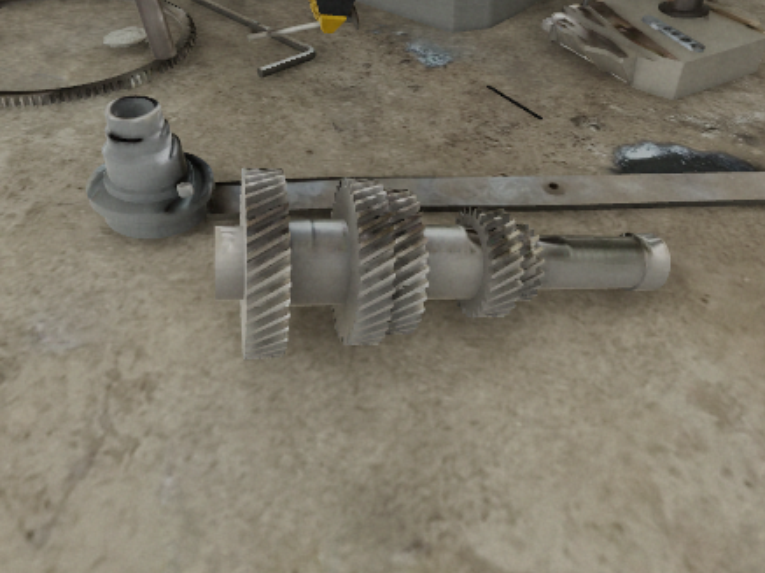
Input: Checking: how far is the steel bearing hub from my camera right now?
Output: The camera is 66.8 cm from the steel bearing hub.
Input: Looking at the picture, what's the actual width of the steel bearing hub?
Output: I'd say 11.0 cm.
